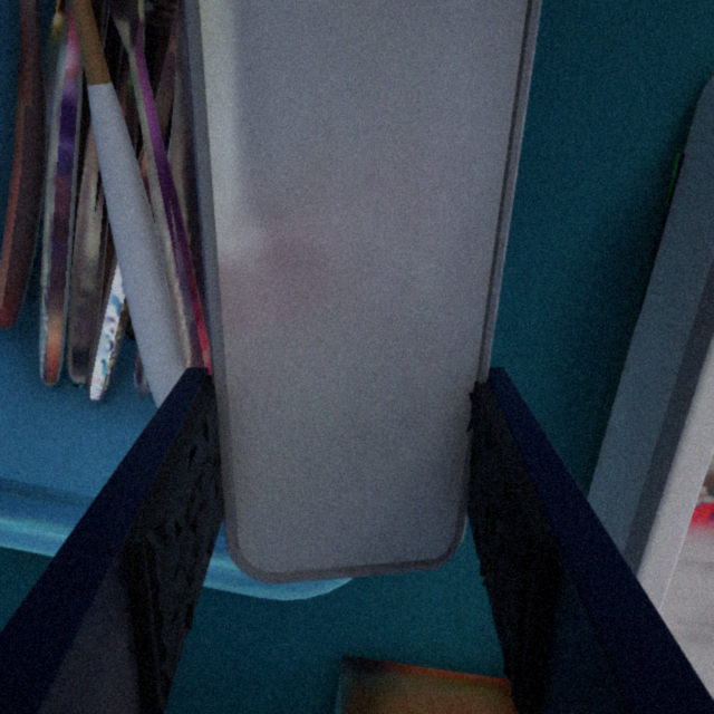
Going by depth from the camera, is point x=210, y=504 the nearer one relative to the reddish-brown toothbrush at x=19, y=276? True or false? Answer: true
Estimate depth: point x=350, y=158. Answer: 4.6in
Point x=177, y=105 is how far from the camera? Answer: 9.2in
